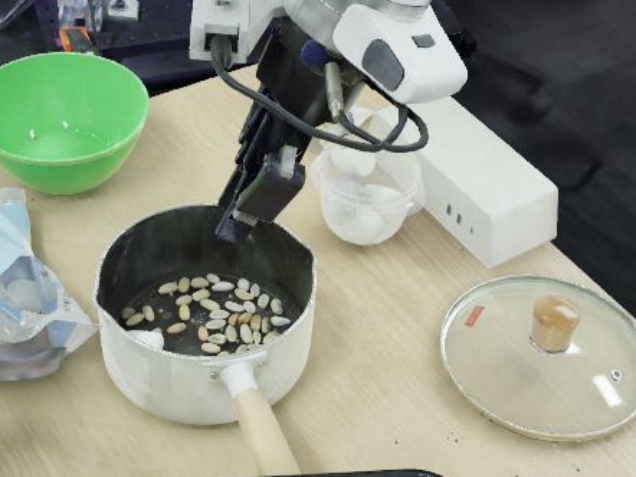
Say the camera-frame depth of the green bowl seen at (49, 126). 112.4 cm or so.
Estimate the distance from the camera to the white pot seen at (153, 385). Somewhere near 86.6 cm.
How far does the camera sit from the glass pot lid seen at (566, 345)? It's about 92.8 cm away.
